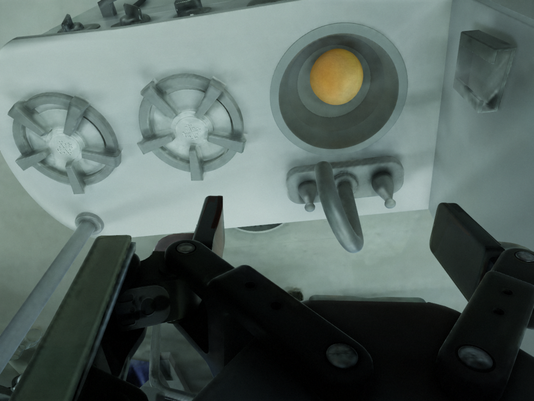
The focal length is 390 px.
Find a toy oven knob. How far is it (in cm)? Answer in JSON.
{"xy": [138, 18], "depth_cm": 46.4}
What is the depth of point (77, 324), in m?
0.08
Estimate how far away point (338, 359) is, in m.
0.07
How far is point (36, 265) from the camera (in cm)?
132.0
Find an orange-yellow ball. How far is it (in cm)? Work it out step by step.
Location: (331, 74)
Endpoints: (317, 96), (356, 57)
Span in the image = sqrt((356 - 317)^2 + (96 - 57)^2) = 55 px
Real span ≈ 6.3 cm
Depth = focal length * real span / span in the image = 390 * 6.3 / 55 = 44.7 cm
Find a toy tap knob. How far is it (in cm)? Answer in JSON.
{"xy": [382, 179], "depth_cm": 50.5}
